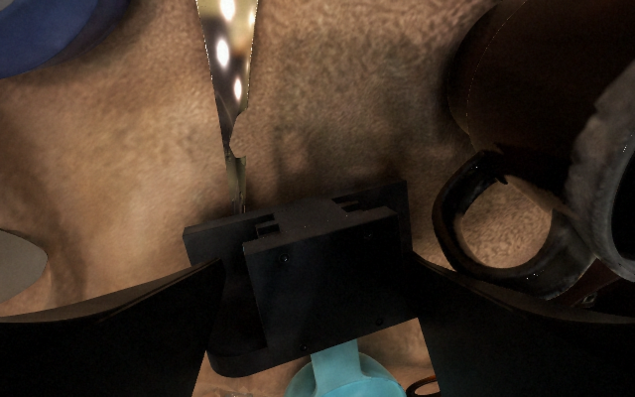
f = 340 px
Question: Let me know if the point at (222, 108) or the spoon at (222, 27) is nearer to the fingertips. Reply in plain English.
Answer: If you compare the point at (222, 108) and the spoon at (222, 27), the one nearest the gripper jaws is the point at (222, 108).

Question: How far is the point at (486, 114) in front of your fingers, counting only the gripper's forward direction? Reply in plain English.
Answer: Along the gripper's pointing direction, the point at (486, 114) lies ahead of the fingertips by 15 mm.

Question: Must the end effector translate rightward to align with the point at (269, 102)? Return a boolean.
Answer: false

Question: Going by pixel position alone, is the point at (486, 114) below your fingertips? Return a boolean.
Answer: False.

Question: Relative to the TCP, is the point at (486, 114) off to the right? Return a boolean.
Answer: true

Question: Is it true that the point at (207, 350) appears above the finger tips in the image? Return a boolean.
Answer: False.

